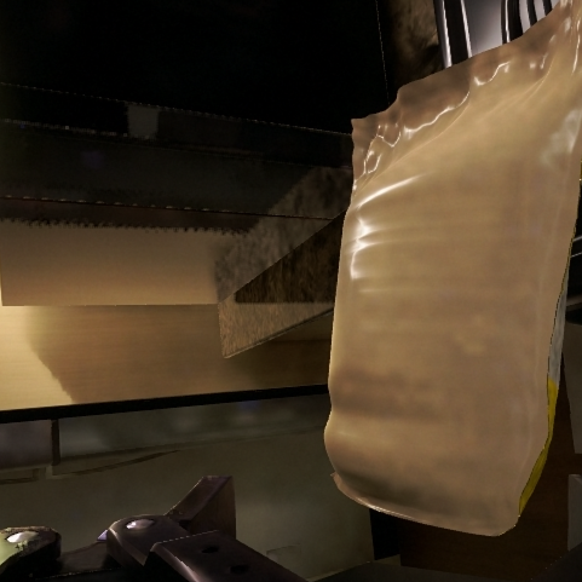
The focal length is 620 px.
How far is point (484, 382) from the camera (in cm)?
30.8
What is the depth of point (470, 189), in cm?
31.2
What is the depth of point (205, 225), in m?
0.679
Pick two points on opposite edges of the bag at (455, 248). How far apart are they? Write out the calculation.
Real span ~ 27.6 cm
Endpoints: (422, 523), (479, 53)
Span in pixels = sqrt((479 - 422)**2 + (523 - 53)**2) = 473 px
